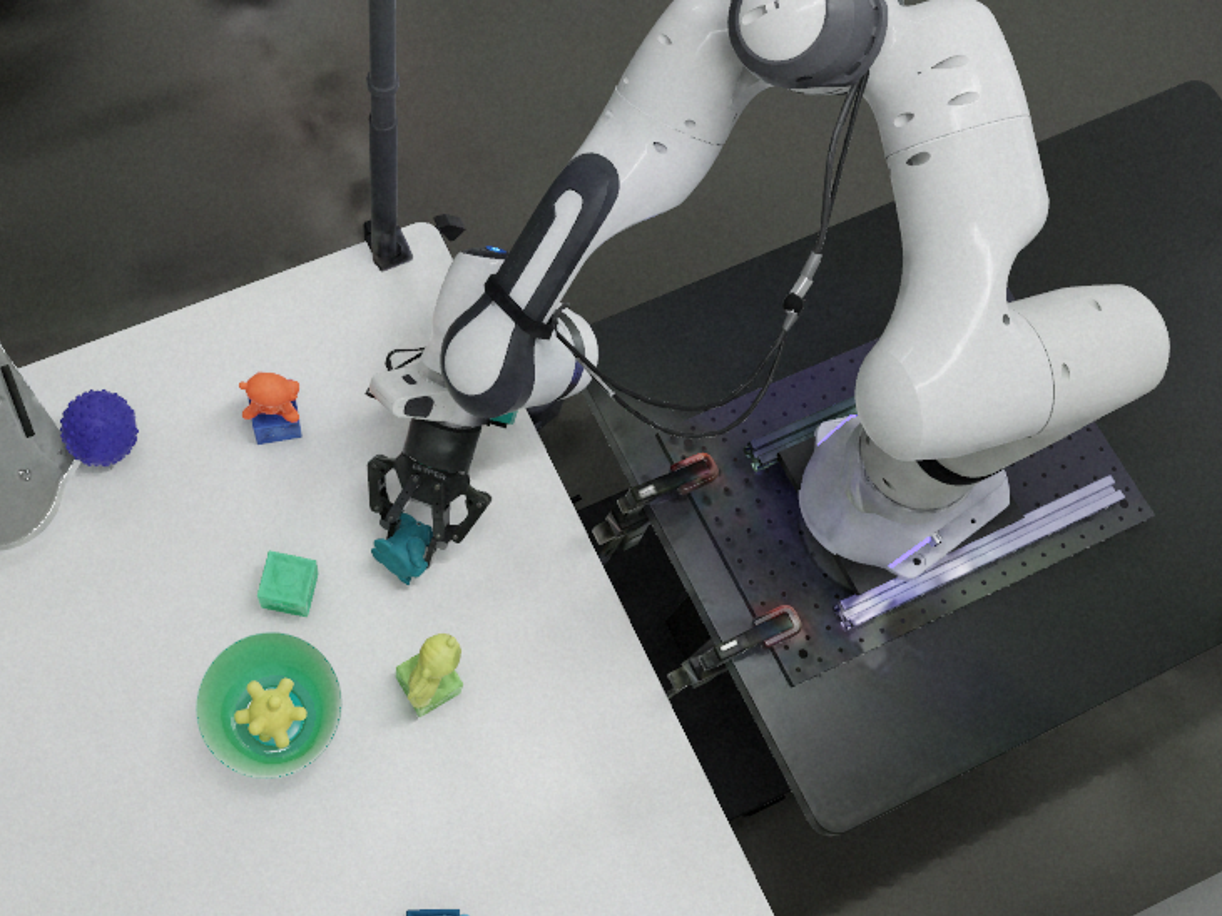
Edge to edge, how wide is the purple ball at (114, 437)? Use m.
0.08 metres.
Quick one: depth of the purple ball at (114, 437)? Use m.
1.46 metres.
